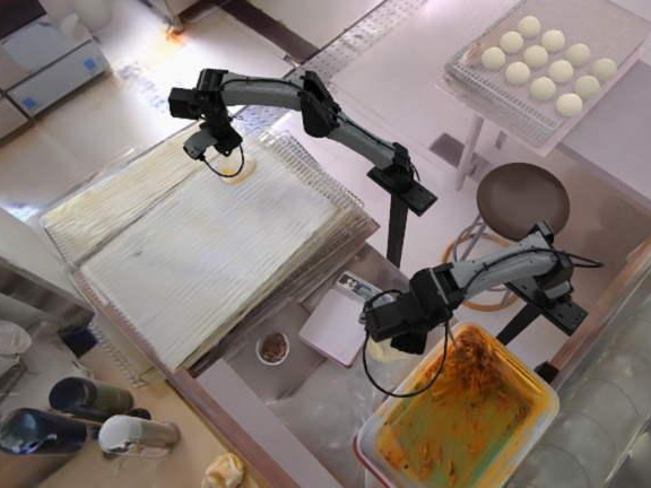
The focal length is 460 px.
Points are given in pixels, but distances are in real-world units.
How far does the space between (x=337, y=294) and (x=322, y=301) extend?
41mm

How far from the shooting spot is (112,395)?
1.029m

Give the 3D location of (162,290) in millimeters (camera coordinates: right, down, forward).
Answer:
(-398, 115, 1163)

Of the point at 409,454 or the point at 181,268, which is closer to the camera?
the point at 409,454

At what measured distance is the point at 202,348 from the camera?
43.67 inches

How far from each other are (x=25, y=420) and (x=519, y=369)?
3.261 feet

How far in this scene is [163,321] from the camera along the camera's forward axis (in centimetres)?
112.8

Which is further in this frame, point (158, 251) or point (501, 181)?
point (501, 181)

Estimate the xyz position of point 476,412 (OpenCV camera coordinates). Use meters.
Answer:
(0.355, 0.398, 1.054)

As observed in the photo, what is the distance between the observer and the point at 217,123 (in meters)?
1.134

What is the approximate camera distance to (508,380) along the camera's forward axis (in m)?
1.071

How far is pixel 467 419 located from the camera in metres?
1.050

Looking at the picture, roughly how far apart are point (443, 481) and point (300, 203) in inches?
29.67

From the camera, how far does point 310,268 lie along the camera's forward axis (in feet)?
3.986

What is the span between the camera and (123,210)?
1.459 m

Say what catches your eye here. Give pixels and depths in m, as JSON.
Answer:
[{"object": "brown round disc", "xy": [503, 199], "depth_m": 1.424}, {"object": "white rectangular sheet", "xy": [251, 236], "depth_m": 1.206}, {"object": "steel flask", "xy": [139, 439], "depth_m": 0.891}]

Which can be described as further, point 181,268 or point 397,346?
point 181,268

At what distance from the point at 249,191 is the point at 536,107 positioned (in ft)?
2.872
